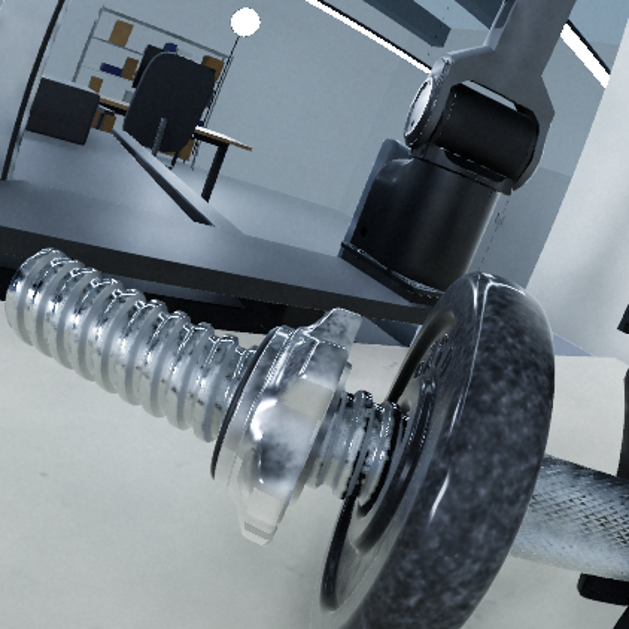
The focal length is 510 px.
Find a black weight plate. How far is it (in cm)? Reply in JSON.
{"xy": [374, 573], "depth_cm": 6.5}
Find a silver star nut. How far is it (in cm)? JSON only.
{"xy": [258, 446], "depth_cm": 8.3}
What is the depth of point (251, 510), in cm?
8.0
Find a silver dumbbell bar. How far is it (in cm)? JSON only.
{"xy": [91, 342], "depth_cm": 9.5}
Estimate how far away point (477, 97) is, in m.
0.345
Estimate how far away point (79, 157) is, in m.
0.498
